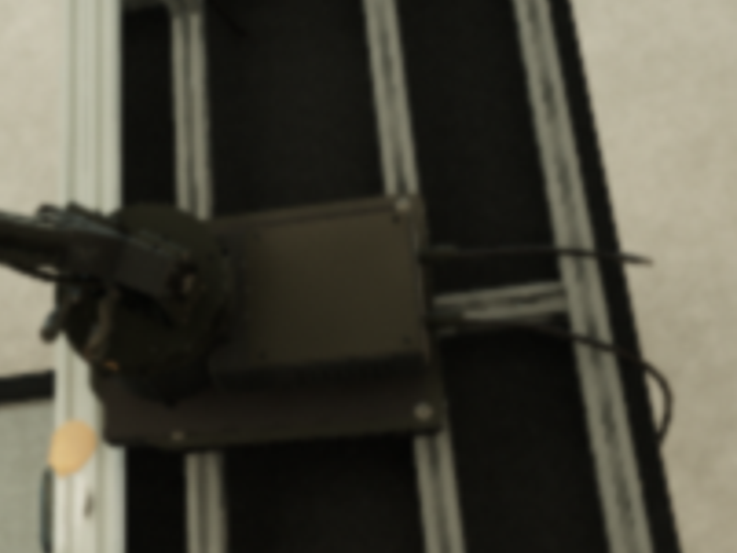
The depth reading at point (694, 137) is 1579 mm.
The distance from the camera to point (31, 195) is 1647 mm.
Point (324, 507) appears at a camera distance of 780 mm.
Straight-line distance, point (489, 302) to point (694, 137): 841 mm.
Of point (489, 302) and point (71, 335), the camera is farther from point (489, 302).
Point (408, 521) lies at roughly 772 mm from the camera.
